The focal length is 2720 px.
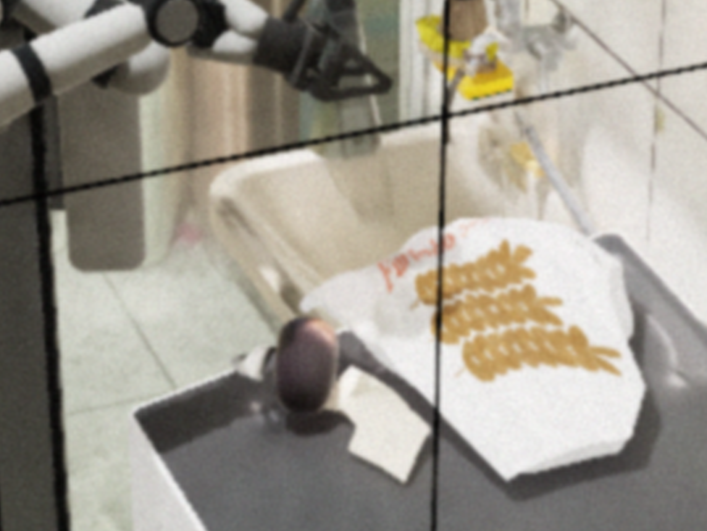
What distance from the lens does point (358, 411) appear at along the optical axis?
2960mm

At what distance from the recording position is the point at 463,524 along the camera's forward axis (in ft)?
9.223

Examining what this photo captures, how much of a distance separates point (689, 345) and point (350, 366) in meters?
0.374

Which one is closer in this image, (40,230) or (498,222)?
(498,222)

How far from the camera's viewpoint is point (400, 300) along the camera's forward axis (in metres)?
3.011

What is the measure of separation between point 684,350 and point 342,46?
514 mm

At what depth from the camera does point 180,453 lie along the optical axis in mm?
2979

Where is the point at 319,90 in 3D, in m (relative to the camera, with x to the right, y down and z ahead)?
(-0.036, -0.183, 2.864)

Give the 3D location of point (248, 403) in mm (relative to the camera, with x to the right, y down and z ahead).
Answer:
(-117, 154, 3034)

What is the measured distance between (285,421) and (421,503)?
22.2 cm

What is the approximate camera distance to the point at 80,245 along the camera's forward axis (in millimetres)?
3227

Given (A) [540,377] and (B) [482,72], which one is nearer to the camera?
(A) [540,377]

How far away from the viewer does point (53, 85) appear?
2815 mm

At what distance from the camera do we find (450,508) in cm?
283.5

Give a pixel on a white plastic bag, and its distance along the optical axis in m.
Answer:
(542, 290), 2.985 m

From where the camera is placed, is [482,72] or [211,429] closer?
[211,429]

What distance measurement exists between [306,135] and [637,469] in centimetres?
96.9

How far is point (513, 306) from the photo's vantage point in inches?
117.11
